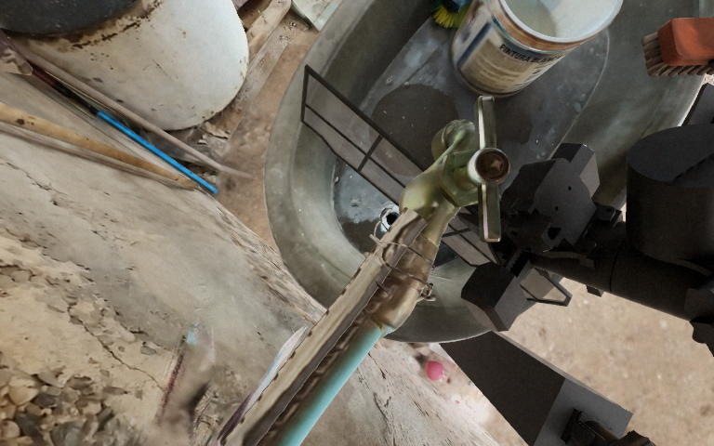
Would you say the blue broom handle near 144,143 or point 487,304 is farther from the camera? Tell me briefly. Answer: The blue broom handle near 144,143 is farther.
Would you say the flat grey panel near 348,128 or the wooden pole near 19,121 is farther from the camera? Tell me briefly. Answer: The wooden pole is farther.
Would you say point 640,206 or the brown wooden scrub brush near 692,37 is farther from the camera? Tell me briefly. Answer: The brown wooden scrub brush near 692,37 is farther.
Would you say point 110,62 or the water tap handle near 483,177 is farther from the camera? Tell me briefly. Answer: Point 110,62 is farther.
Would you say point 152,77 or point 548,271 is farther from the camera? Tell me briefly. Answer: Point 152,77 is farther.
Would you say point 26,64 or point 94,0 is farther from the camera? Tell me briefly. Answer: Point 94,0 is farther.
